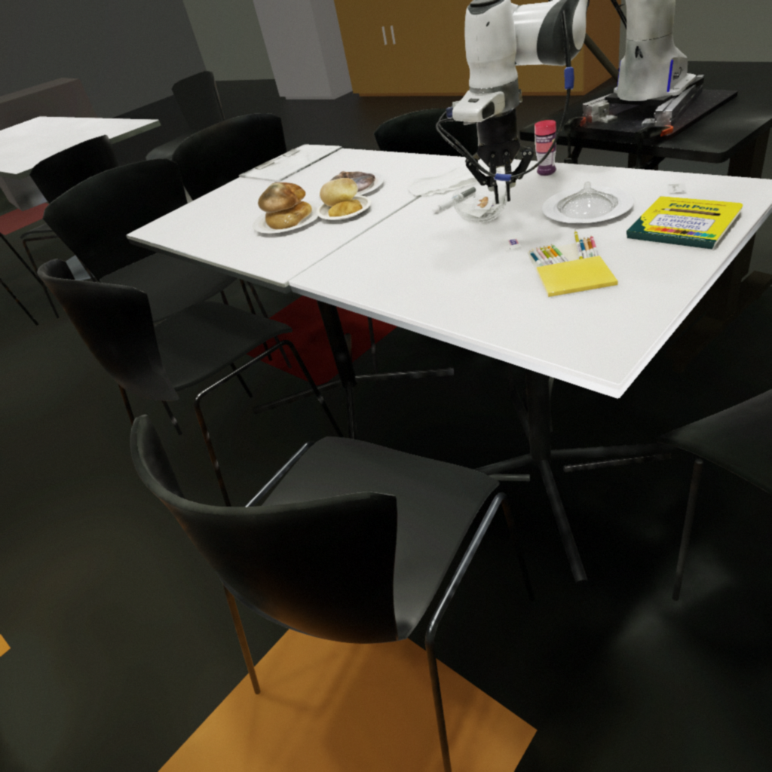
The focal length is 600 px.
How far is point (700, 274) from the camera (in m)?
1.03
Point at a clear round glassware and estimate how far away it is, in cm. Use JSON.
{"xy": [572, 203], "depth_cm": 128.8}
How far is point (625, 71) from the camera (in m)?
1.59
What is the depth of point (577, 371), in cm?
89.3
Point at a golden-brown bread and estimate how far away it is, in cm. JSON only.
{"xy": [303, 211], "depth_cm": 156.1}
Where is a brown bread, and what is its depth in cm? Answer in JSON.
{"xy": [284, 191], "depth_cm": 153.1}
